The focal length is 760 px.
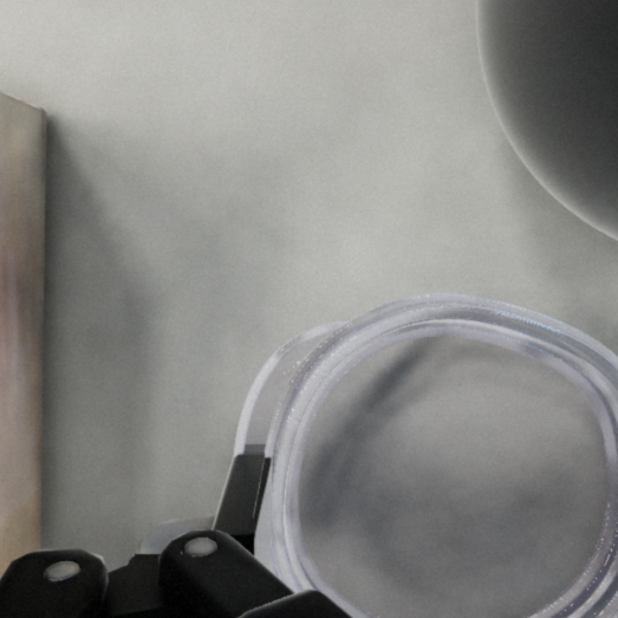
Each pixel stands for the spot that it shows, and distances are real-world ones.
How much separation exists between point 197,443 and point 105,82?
8.1 centimetres

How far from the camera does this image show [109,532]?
0.571ft

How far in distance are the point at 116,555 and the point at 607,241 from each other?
0.428 ft

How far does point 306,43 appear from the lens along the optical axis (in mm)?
162

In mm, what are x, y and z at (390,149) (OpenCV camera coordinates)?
(18, -34, 164)

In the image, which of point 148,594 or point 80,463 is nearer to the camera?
point 148,594

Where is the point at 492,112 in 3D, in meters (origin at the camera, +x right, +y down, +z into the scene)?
(0.039, -0.042, 0.162)

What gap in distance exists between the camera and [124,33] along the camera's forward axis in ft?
0.538

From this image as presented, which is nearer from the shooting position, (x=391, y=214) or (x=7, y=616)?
(x=7, y=616)

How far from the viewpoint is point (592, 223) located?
12.5 centimetres

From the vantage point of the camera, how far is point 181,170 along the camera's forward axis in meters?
0.166

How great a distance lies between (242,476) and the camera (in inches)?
5.39

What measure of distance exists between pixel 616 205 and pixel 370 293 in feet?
0.225

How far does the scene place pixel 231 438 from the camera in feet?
0.561

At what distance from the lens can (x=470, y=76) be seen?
0.162m

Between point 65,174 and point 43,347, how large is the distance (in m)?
0.038

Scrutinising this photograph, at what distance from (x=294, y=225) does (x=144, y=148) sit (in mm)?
36

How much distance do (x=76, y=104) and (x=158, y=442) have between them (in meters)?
0.076

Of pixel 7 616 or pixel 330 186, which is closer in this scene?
pixel 7 616

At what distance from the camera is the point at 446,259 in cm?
16.5

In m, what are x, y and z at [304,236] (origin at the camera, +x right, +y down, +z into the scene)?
(-0.001, -0.016, 0.166)
